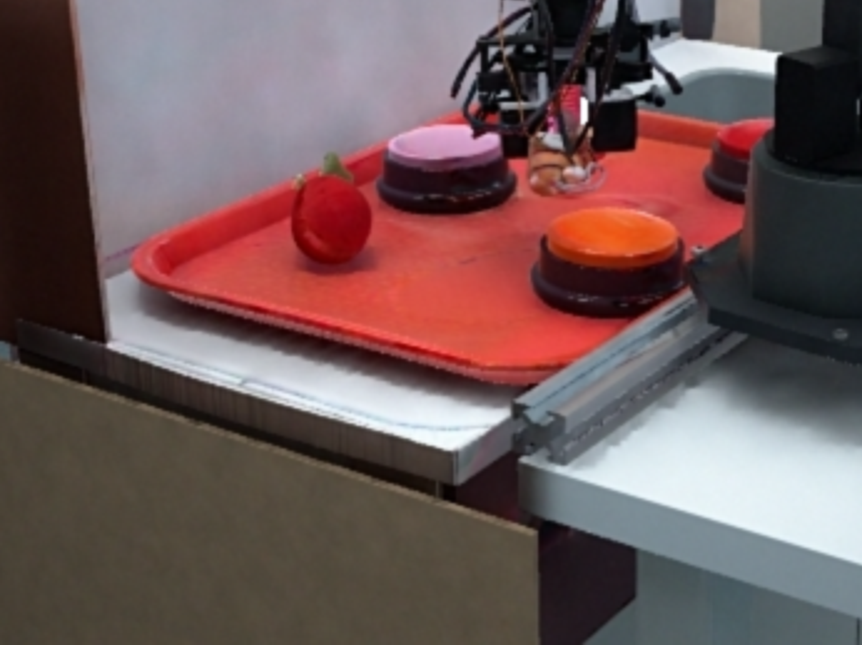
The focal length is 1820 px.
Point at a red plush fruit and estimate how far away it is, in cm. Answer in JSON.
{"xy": [347, 215], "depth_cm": 100.4}
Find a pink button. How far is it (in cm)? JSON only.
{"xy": [417, 173], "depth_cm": 109.6}
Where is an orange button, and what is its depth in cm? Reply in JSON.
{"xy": [579, 247], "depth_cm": 94.9}
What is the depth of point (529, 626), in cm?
80.5
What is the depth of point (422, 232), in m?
1.072
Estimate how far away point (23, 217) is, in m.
0.936
